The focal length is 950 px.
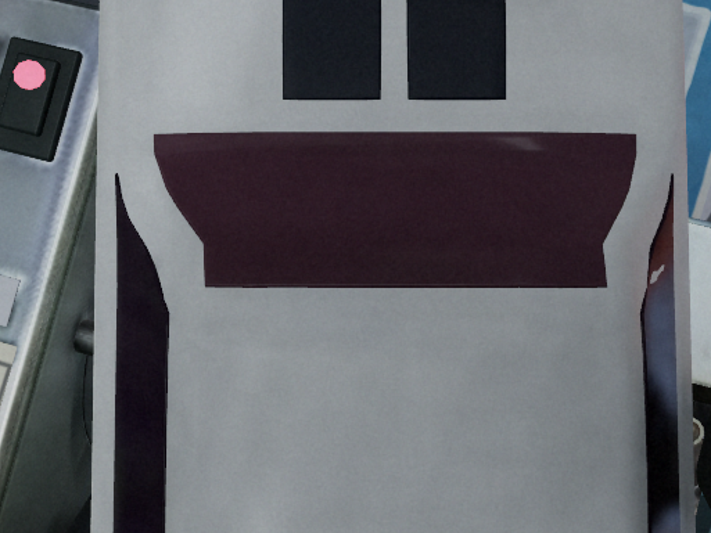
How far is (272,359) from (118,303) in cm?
1.8

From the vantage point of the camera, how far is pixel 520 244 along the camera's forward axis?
7.2cm

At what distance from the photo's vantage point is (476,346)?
0.223 ft

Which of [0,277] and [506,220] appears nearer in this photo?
[506,220]

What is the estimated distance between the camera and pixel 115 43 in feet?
0.267

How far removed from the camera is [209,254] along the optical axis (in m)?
0.071

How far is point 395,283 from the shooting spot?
0.226ft

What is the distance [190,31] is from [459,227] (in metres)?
0.029

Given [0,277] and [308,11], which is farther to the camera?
[0,277]

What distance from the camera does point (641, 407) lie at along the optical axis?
0.228ft

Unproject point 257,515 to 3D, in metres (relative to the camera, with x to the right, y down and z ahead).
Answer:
(-0.007, 0.018, 0.066)

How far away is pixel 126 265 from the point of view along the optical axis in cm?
7.7

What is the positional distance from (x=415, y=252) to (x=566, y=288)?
0.037 feet

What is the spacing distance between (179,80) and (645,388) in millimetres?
45

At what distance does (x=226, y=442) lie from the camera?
0.218 feet

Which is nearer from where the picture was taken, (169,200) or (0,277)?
(169,200)

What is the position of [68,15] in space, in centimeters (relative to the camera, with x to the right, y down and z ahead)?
(-5.5, -4.8, 18.1)

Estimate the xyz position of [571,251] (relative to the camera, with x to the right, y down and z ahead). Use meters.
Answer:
(0.016, -0.001, 0.072)

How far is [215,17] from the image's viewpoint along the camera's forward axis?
0.265ft

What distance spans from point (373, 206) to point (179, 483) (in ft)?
0.084
